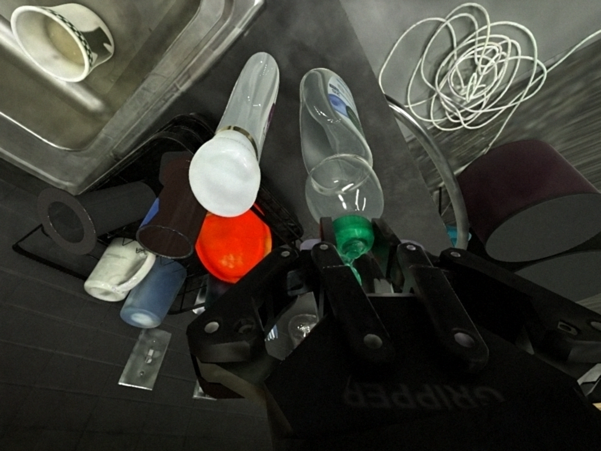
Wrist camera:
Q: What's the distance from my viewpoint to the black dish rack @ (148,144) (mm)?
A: About 257 millimeters
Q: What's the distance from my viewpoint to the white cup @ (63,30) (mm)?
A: About 358 millimeters
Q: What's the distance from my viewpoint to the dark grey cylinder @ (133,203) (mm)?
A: About 343 millimeters
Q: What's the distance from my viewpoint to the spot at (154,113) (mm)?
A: About 355 millimeters
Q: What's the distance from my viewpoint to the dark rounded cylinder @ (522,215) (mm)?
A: About 1128 millimeters
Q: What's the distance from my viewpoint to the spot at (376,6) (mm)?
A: About 924 millimeters
